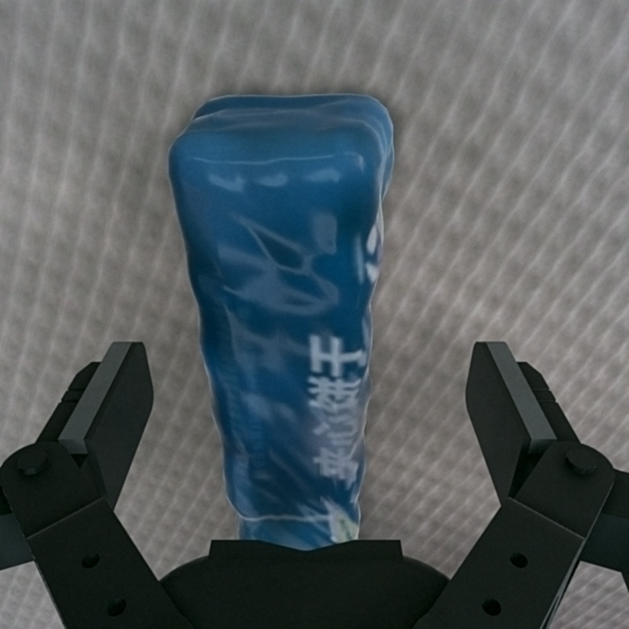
What is the distance between the camera and the long blue snack package at (285, 360)?
Seen from the camera, the long blue snack package at (285, 360) lies at a depth of 13.9 cm.
What is the distance between the camera and the surface at (230, 573)?
Seen from the camera, the surface at (230, 573) lies at a depth of 8.3 cm.
What is the distance between the camera and the surface at (326, 336)?
Seen from the camera, the surface at (326, 336) lies at a depth of 13.5 cm.
What is the distance between the camera and the surface at (247, 552)?
Seen from the camera, the surface at (247, 552) lies at a depth of 8.7 cm.
What is the distance between the camera and the surface at (221, 432)?
Seen from the camera, the surface at (221, 432) lies at a depth of 15.7 cm.
What is the distance between the camera and the surface at (267, 620)?
Seen from the camera, the surface at (267, 620) lies at a depth of 7.7 cm.
